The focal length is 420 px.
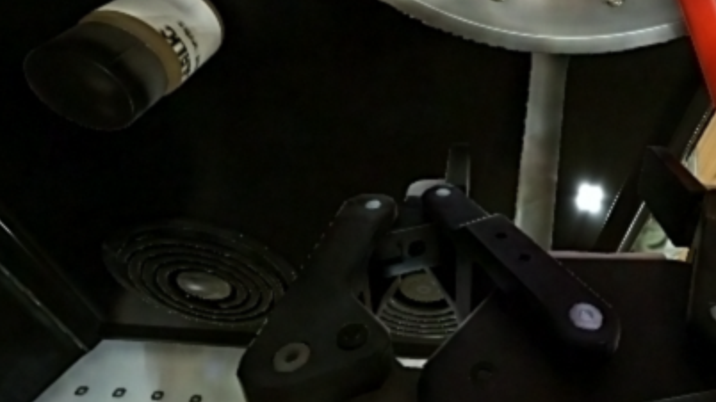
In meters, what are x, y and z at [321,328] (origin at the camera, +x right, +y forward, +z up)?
(-0.004, 0.082, -0.022)

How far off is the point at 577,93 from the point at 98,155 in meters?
0.354

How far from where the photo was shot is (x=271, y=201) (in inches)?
15.01

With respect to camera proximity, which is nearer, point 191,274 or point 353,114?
point 353,114

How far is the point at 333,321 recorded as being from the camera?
8.3cm

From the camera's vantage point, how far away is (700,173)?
3.968 feet

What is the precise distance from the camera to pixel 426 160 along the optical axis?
12.16 inches

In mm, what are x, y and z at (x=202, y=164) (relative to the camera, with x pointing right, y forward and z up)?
(-106, 366, 32)

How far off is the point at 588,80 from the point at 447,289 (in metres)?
0.191

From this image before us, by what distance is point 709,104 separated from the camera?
205 mm

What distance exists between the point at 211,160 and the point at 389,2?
0.222 meters

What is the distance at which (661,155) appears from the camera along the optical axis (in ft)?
0.405

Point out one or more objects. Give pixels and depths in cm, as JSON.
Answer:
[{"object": "small spice jar", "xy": [168, 27], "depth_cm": 22.9}, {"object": "stove coil", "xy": [223, 273], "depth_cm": 45.2}]

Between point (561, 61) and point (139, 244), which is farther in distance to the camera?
point (139, 244)

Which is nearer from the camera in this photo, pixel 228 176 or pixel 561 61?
pixel 561 61

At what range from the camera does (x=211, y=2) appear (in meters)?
0.256

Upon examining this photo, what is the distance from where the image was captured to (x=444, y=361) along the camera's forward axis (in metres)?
0.074

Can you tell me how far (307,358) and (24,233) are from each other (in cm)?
48.6
